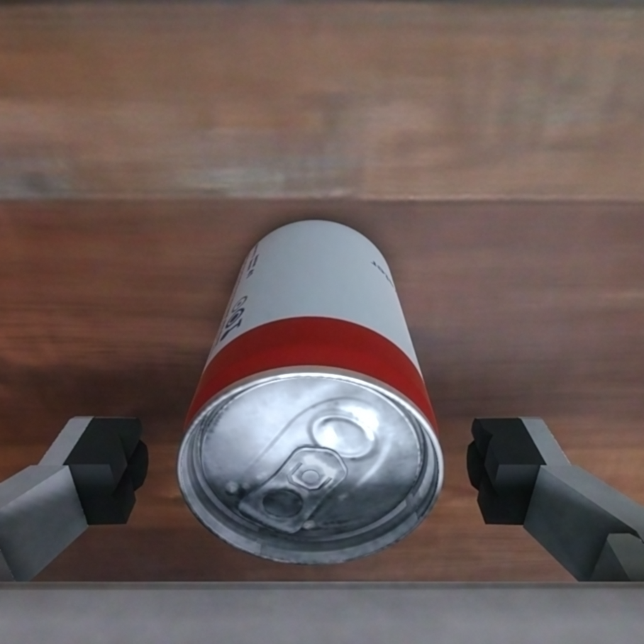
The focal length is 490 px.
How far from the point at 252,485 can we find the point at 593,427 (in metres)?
0.17

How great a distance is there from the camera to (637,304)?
0.18 metres

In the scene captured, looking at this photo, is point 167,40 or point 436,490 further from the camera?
point 167,40

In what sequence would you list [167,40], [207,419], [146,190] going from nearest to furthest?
[207,419], [167,40], [146,190]

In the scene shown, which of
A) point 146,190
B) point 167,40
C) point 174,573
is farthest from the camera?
point 174,573

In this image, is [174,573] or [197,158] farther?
[174,573]

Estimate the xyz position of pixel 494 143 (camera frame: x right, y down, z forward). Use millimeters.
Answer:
(53, -55, 149)

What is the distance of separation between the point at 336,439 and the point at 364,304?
32mm

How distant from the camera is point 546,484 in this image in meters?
0.10

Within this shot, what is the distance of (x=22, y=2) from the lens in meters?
0.13

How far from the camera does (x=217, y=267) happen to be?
6.66 inches

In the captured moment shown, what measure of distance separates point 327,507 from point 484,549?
17.6cm

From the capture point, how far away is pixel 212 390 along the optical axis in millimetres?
91

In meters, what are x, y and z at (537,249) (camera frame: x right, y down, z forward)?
(0.073, -0.025, 0.166)

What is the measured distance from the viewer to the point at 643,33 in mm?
135

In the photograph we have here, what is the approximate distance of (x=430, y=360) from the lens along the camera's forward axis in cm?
18.8

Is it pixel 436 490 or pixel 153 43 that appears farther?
pixel 153 43

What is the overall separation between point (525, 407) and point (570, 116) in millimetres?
110

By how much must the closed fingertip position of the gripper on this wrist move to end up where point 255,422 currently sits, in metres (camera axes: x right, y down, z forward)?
(-0.009, -0.008, -0.026)

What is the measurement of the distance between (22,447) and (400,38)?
21.4 cm

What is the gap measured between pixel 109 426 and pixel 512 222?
5.30 inches

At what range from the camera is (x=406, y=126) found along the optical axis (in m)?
0.15

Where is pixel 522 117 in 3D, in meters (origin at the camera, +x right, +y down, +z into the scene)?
(0.060, -0.061, 0.146)

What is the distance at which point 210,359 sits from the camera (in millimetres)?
106

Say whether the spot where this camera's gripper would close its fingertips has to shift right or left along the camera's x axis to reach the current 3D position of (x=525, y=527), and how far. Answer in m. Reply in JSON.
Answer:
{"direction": "right", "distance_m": 0.047}

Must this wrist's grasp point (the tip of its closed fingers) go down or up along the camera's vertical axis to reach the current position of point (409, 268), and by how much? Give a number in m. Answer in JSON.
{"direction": "up", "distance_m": 0.046}

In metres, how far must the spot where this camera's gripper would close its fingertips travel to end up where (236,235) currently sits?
0.08
